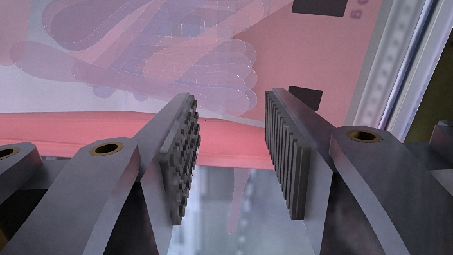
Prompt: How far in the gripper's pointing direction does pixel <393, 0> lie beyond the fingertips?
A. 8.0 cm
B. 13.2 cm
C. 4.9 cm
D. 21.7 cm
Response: A

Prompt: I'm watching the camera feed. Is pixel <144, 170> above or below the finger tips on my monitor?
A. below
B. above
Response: A

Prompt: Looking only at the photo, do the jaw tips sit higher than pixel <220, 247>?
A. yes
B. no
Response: A

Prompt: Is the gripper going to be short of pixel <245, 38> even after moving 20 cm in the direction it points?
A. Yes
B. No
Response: B

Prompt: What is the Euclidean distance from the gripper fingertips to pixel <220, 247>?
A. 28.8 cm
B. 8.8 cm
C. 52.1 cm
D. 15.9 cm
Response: A

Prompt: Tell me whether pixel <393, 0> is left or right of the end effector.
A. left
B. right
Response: B

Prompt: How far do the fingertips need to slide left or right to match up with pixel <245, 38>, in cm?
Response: Right: 1.2 cm.

